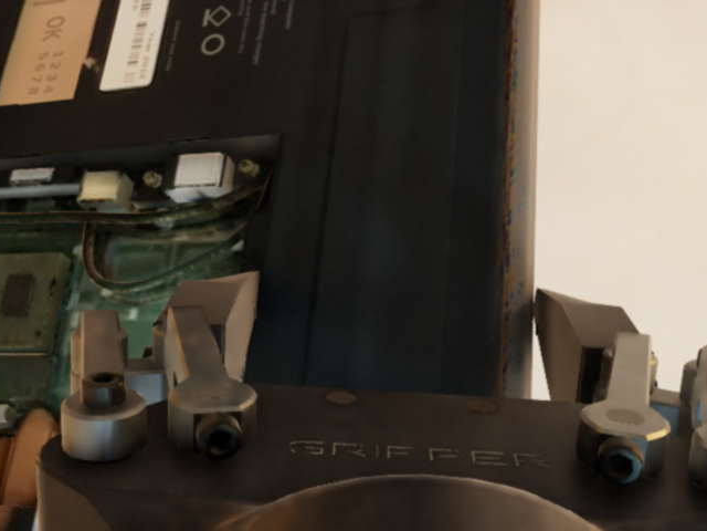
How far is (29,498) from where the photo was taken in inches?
9.24

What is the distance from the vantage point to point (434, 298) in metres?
0.216

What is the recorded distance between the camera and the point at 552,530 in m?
0.089

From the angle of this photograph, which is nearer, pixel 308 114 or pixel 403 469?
pixel 403 469

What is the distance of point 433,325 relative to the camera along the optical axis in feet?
0.701

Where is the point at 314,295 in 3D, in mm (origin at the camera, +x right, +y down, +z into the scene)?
(-9, 7, 226)

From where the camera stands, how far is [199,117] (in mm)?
259

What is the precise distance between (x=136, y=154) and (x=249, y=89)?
0.117ft

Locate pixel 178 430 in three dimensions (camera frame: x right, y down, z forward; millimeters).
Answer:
(-21, 20, 122)

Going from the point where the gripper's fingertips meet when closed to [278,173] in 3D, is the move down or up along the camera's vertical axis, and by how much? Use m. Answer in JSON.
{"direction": "up", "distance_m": 0.029}

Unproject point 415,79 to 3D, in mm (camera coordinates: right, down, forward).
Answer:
(15, -46, 243)

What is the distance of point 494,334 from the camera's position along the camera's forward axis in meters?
0.211

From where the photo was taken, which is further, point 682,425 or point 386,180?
point 386,180

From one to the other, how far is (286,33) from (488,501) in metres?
0.194

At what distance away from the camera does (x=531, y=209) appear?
9.17 inches

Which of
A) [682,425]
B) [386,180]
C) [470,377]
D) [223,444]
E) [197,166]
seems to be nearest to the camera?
[223,444]

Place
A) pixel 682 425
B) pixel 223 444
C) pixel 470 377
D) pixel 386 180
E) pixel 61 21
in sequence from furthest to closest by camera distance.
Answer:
pixel 61 21 > pixel 386 180 > pixel 470 377 > pixel 682 425 > pixel 223 444

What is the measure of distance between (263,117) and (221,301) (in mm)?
79

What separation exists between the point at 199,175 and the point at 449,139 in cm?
6.7

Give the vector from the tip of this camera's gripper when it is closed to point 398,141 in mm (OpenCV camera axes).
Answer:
(1, -36, 1)

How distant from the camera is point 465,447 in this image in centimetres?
12.8

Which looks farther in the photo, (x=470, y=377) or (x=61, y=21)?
(x=61, y=21)

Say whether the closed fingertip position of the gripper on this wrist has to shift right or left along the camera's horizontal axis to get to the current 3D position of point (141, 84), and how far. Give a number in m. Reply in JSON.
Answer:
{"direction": "left", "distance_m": 0.067}

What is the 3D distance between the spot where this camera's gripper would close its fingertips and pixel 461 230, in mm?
24

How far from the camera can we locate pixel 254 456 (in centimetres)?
12.2

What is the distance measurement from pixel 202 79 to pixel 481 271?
9.7 cm
